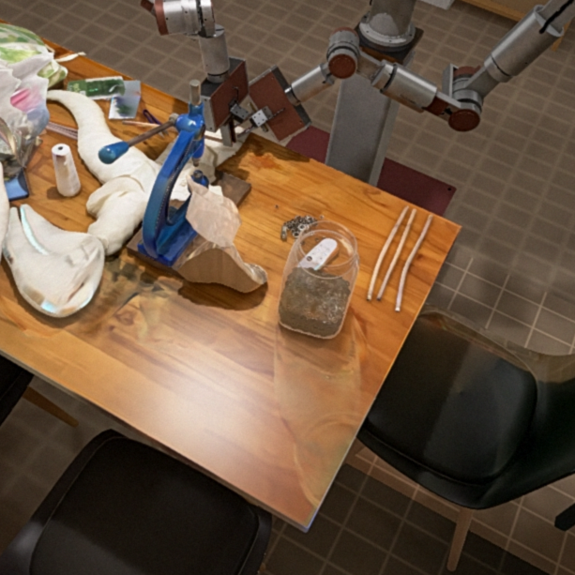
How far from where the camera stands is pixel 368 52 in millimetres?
1643

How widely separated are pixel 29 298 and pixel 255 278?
0.429 meters

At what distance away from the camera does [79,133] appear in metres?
1.573

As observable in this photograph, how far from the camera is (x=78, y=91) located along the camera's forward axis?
1673 mm

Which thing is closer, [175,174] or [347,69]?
[175,174]

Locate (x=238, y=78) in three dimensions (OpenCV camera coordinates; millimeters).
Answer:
(-102, -436, 1421)

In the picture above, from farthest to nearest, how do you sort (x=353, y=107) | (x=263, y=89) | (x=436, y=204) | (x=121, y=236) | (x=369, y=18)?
(x=436, y=204) → (x=353, y=107) → (x=369, y=18) → (x=263, y=89) → (x=121, y=236)

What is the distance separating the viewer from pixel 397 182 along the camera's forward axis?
2271 millimetres

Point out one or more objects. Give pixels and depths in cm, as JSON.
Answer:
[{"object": "green packet", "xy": [97, 92], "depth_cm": 167.8}, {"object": "blue eyelet press", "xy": [164, 234], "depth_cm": 136.2}]

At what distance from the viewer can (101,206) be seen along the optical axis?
1434mm

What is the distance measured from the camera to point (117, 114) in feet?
5.365

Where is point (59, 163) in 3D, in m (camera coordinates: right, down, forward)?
(-0.470, -0.255, 1.402)

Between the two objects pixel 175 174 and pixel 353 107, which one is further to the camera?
pixel 353 107

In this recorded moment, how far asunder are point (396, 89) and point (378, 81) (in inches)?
1.71

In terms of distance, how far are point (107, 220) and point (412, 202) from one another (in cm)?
113.8

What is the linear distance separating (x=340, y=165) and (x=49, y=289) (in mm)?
970

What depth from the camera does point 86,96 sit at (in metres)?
1.667

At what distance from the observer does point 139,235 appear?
55.48 inches
